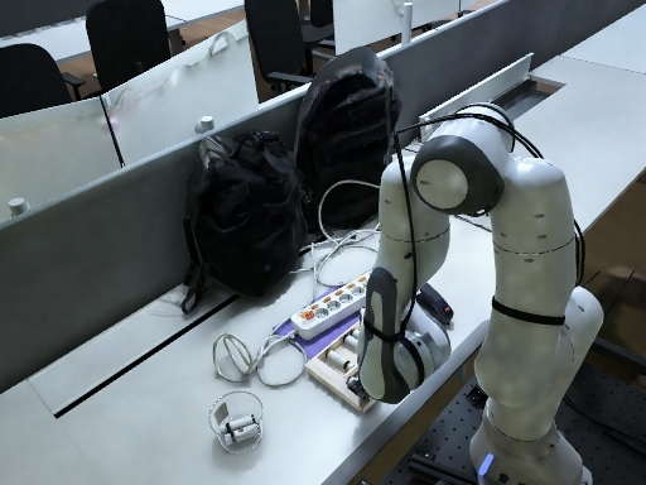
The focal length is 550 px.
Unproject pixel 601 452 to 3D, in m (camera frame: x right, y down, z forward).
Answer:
(0.561, 0.424, 1.102)

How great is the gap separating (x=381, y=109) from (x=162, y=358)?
964 mm

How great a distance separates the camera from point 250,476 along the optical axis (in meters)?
1.137

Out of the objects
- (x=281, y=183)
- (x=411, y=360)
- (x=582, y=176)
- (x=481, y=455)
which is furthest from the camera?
(x=582, y=176)

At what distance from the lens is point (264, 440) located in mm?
1202

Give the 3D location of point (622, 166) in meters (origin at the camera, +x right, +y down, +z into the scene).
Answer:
(1.113, -0.283, 2.027)

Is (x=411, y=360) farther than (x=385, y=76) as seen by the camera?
No

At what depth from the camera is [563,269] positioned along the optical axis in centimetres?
74.5

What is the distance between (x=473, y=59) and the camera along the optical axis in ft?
7.668

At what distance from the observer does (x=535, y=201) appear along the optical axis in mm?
704

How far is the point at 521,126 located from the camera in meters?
2.311

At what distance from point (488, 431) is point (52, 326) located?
1.067 meters

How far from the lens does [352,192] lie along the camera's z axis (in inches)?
70.52

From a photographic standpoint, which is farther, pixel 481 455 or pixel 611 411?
pixel 611 411

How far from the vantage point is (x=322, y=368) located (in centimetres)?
131.3

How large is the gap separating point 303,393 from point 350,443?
17.2cm

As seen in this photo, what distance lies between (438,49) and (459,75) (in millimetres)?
235
